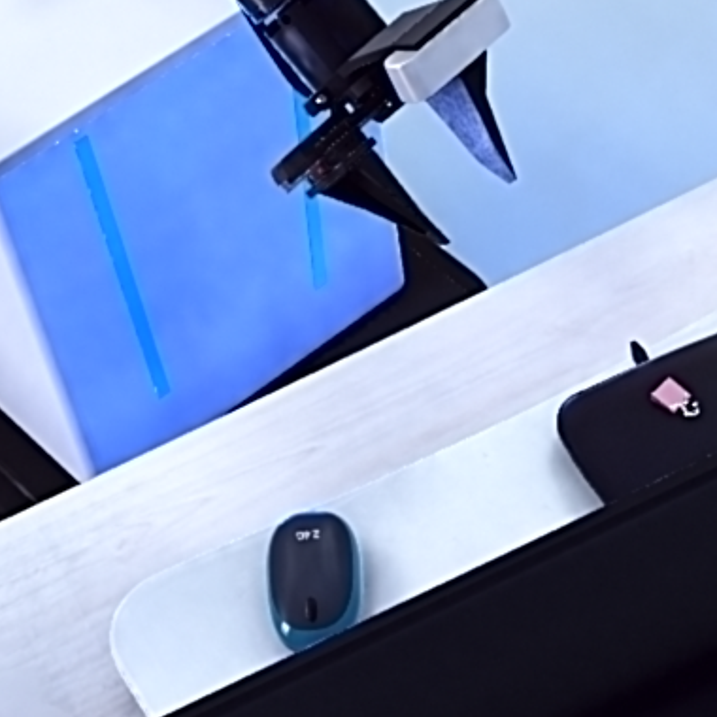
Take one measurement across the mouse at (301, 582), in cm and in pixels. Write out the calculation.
True size ≈ 5.5 cm
Opposite edges: (266, 582), (361, 582)
Size in pixels = 361 - 266 = 95 px
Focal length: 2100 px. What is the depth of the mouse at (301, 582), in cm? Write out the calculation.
Distance from the camera = focal length · true size / size in pixels = 2100 · 5.5 / 95 = 121.6 cm
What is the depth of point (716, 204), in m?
1.495
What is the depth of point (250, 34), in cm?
183.9
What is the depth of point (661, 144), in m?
2.576
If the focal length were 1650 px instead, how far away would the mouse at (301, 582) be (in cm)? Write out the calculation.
Distance from the camera = focal length · true size / size in pixels = 1650 · 5.5 / 95 = 95.5 cm
